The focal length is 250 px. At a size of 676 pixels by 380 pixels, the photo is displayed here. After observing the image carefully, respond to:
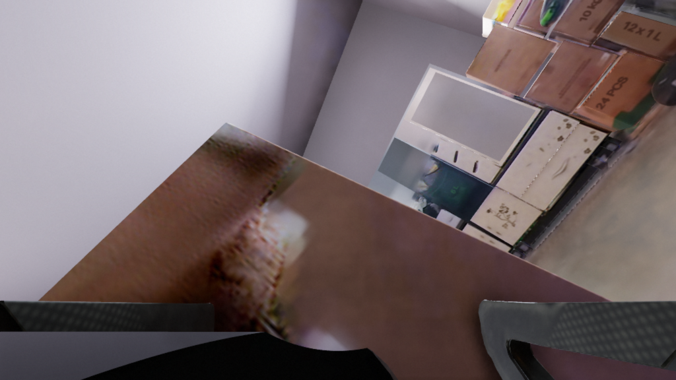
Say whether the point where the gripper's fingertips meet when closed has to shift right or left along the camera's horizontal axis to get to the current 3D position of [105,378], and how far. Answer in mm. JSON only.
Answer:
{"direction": "left", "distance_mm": 17}

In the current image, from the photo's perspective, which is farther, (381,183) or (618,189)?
(381,183)

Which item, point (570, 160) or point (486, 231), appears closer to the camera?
point (570, 160)

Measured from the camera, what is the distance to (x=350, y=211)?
4.57 inches

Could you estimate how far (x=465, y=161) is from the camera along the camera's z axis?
66.07 inches

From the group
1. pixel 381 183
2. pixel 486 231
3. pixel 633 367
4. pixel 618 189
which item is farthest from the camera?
pixel 381 183

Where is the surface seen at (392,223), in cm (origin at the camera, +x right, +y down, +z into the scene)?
(2.5, 1.5, 11.4)

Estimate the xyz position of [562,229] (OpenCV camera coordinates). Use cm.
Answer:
(125.2, 21.9, 140.7)

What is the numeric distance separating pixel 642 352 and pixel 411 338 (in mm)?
62

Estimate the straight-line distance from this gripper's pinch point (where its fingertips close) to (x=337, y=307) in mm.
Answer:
9

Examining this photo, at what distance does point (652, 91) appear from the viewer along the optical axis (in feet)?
3.96

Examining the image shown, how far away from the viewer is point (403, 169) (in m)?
1.89

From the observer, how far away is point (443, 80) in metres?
1.66

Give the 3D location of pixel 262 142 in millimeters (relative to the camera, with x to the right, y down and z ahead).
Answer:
(-40, -25, 134)

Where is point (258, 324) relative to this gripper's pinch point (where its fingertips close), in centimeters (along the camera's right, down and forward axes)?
(-3.2, 0.4, 0.4)

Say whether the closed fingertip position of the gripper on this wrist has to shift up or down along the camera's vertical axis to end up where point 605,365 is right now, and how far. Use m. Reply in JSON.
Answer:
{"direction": "down", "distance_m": 0.017}

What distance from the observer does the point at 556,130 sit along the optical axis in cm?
143.0

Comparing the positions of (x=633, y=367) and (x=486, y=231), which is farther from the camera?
(x=486, y=231)

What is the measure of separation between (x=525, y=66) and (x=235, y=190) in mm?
1893

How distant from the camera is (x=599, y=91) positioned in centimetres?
131.1

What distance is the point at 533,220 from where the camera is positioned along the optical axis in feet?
5.10

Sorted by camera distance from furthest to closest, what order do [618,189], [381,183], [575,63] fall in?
[381,183] > [575,63] > [618,189]

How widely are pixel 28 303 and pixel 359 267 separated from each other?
88 mm

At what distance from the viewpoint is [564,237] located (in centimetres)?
133.8

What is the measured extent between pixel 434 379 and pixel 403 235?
0.169ft

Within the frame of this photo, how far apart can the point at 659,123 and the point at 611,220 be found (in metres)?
0.55

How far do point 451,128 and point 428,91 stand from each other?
0.30 metres
